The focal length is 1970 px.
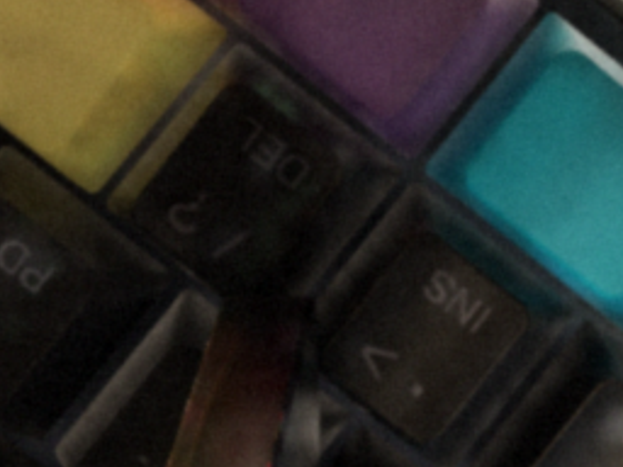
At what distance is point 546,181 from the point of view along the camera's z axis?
161mm

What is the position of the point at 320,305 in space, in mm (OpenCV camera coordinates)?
(1, 6, 167)

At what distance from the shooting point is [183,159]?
16.0cm

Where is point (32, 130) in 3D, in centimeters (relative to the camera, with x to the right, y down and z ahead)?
(-2.2, -0.8, 16.1)

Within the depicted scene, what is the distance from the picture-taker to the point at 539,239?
0.529 feet

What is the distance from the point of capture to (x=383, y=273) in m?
0.16

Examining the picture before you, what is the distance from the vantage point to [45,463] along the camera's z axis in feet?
0.57

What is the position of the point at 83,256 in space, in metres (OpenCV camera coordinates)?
(-0.018, 0.002, 0.161)

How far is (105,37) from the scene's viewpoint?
0.526 feet

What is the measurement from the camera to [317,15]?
162 mm

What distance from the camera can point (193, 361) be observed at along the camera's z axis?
0.16 metres

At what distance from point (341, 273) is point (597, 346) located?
2.3 cm

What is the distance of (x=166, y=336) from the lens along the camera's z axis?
0.17 meters

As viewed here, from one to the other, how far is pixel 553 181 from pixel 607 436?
21mm
